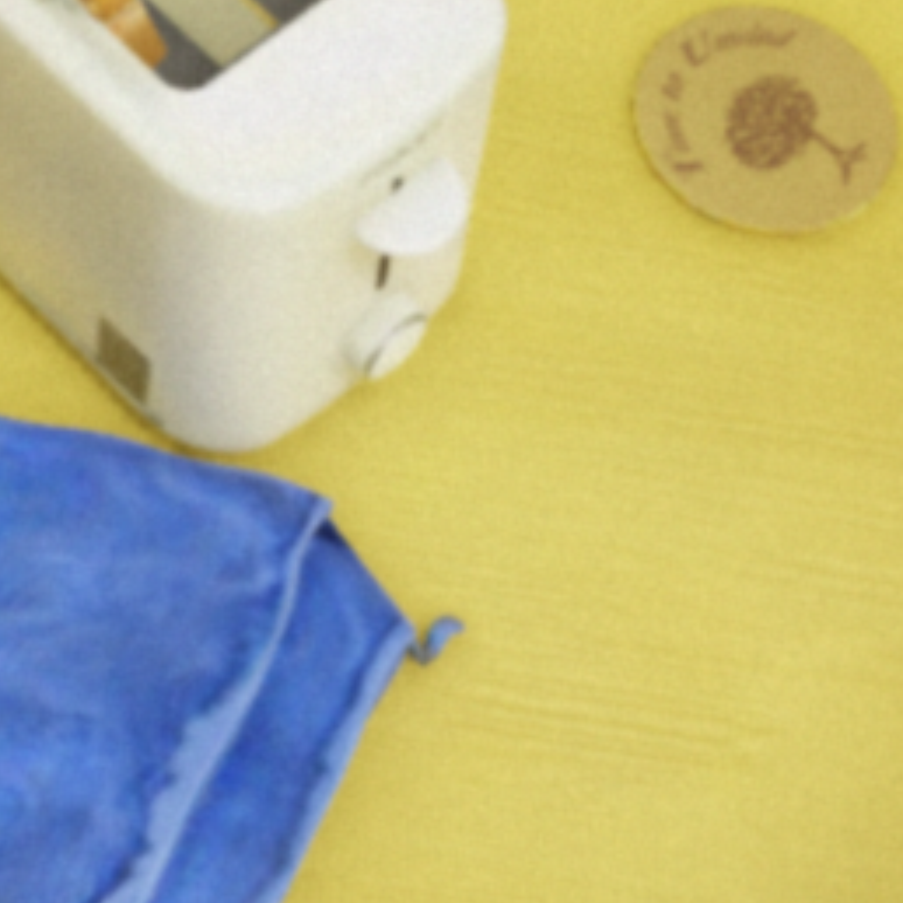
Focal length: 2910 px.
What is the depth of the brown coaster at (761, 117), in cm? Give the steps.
Actual size ≈ 9.7 cm
Opposite edges: (644, 61), (885, 181)
Size in the image = √((885 - 644)² + (181 - 61)²) = 269 px
Depth = focal length · actual size / size in the image = 2910 · 9.7 / 269 = 104.9 cm
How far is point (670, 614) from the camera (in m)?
0.95
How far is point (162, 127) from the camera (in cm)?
83.6
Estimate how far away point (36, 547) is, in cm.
89.9
